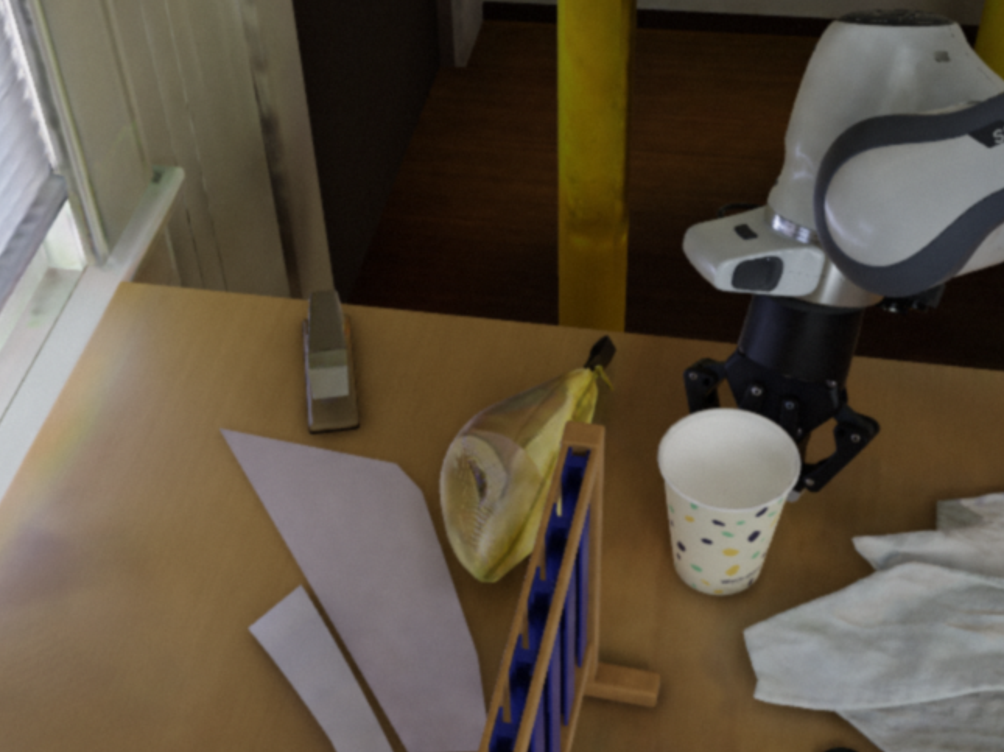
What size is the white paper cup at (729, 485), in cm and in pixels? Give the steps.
Physical size ≈ 13.0 cm
Opposite edges: (729, 407), (729, 594)
Size in the image = 594 - 407 = 187 px
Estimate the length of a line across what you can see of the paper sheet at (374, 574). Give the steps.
Physical size ≈ 10.0 cm
Opposite edges: (322, 605), (437, 538)
Size in the image = √((437 - 322)² + (605 - 538)²) = 133 px
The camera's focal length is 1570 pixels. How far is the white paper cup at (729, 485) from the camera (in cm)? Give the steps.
Distance = focal length · physical size / size in the image = 1570 · 13.0 / 187 = 109.1 cm
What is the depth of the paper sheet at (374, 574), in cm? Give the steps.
Distance = focal length · physical size / size in the image = 1570 · 10.0 / 133 = 118.0 cm
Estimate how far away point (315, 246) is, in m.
2.09
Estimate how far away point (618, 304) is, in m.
1.77
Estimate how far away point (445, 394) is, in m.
1.25
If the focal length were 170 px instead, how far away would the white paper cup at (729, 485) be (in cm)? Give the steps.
Distance = focal length · physical size / size in the image = 170 · 13.0 / 187 = 11.8 cm
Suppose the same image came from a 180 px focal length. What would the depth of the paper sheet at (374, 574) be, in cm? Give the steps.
Distance = focal length · physical size / size in the image = 180 · 10.0 / 133 = 13.5 cm
